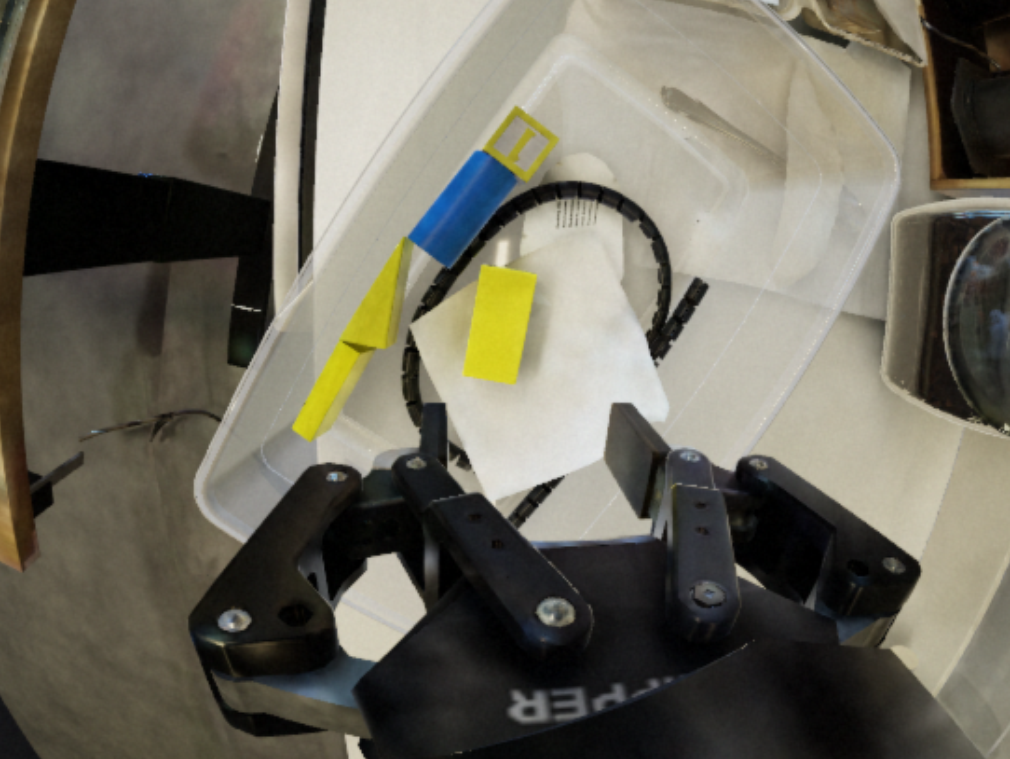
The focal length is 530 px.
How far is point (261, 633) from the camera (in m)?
0.068
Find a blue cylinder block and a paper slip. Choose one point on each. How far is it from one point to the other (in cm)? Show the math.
Blue cylinder block: at (483, 198), depth ≈ 25.7 cm
Paper slip: at (599, 217), depth ≈ 28.6 cm
Offset across the image ≈ 6.9 cm
Depth offset = 28.6 − 25.7 = 2.9 cm
Distance = √(offset across the image² + depth offset²) = √(6.9² + 2.9²) = 7.5 cm
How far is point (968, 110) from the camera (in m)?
0.225
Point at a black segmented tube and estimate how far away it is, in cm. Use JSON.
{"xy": [621, 207], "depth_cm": 27.4}
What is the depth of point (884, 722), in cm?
2.8
